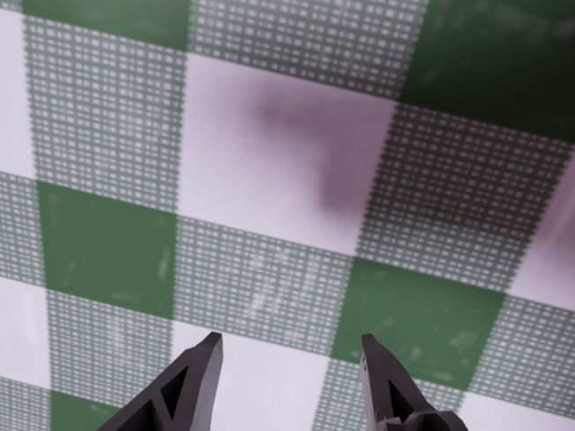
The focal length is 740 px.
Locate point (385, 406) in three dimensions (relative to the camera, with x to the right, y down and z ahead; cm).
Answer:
(1.2, 2.4, 9.3)

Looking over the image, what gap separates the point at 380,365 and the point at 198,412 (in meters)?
0.024

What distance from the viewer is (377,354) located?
99 millimetres

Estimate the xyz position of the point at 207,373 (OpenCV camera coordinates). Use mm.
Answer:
(-10, 20, 95)

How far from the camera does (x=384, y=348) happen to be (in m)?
0.100

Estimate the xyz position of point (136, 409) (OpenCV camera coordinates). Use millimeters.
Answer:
(-18, 22, 87)

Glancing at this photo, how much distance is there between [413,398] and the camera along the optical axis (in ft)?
0.304

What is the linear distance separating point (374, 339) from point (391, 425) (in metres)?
0.019

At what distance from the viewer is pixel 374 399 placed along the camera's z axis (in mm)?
94

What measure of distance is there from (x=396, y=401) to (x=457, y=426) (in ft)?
0.041

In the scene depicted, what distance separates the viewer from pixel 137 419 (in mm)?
87

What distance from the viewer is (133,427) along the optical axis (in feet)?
0.285

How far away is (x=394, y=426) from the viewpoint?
0.278ft

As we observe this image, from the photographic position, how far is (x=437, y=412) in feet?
0.283

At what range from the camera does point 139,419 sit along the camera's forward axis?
88 mm
